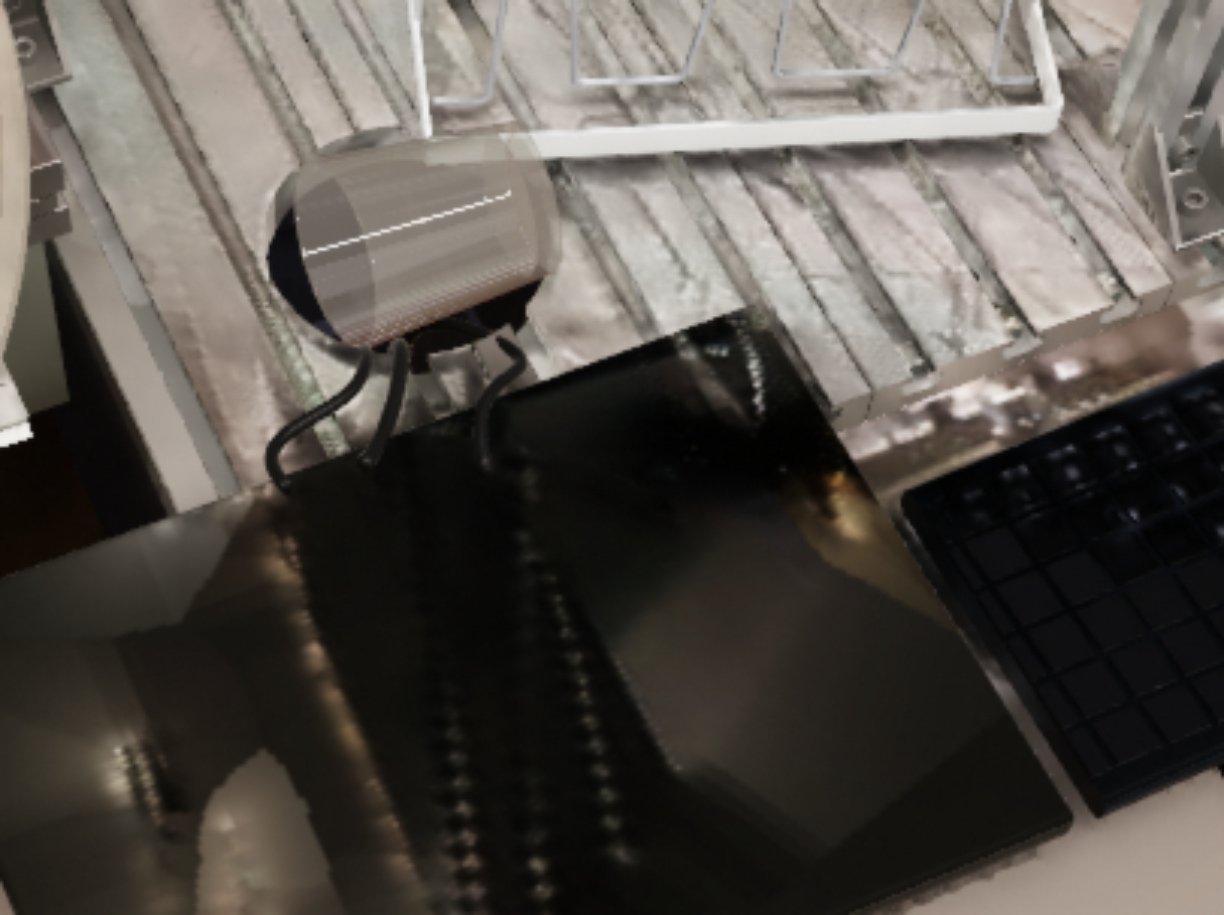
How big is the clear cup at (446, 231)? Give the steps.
True size ≈ 9.6 cm
Edges: (302, 260), (558, 209)
Apparent size = sqrt((558 - 302)^2 + (260 - 209)^2) = 261 px
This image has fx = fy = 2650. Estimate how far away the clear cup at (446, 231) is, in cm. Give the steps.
Depth = focal length * true size / apparent size = 2650 * 9.6 / 261 = 97.5 cm
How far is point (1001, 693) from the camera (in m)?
0.880
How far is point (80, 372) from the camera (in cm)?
149.0
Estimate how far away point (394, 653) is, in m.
0.858
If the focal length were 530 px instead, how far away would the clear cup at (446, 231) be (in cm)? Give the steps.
Depth = focal length * true size / apparent size = 530 * 9.6 / 261 = 19.5 cm
